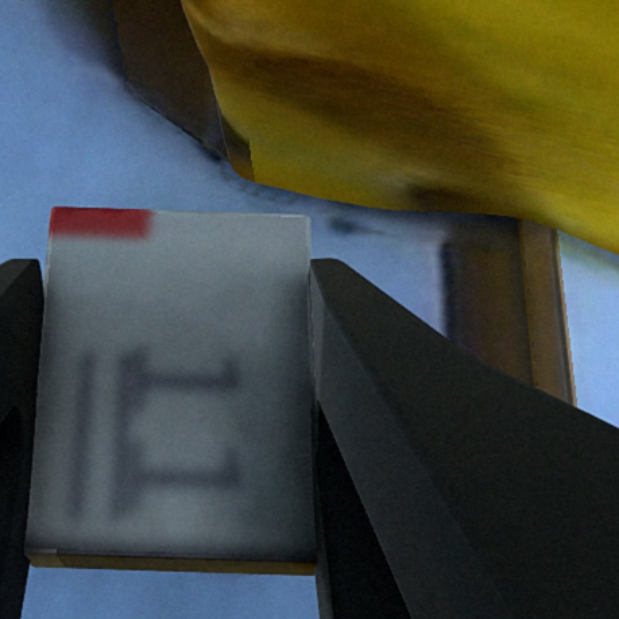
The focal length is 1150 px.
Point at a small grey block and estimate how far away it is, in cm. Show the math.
Position in the image: (150, 424)
Endpoints: (170, 571), (181, 210)
Size in the image = sqrt((181 - 170)^2 + (571 - 210)^2) = 361 px
Real size ≈ 3.3 cm
Distance = focal length * real size / size in the image = 1150 * 3.3 / 361 = 10.5 cm
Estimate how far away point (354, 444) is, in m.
0.075
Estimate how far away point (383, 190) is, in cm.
17.4
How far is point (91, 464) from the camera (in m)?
0.100
